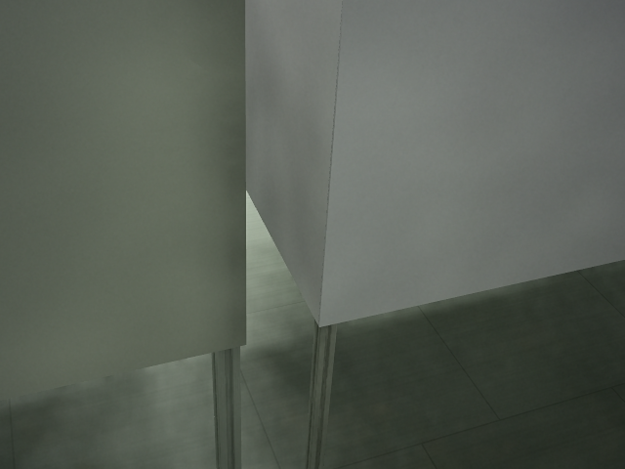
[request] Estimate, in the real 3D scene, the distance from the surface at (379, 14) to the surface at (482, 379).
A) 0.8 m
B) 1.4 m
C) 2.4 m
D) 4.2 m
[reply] B)
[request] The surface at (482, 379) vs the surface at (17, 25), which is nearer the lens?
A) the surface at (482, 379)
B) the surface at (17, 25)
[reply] B)
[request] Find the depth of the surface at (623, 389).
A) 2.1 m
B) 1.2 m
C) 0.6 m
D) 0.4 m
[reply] A)
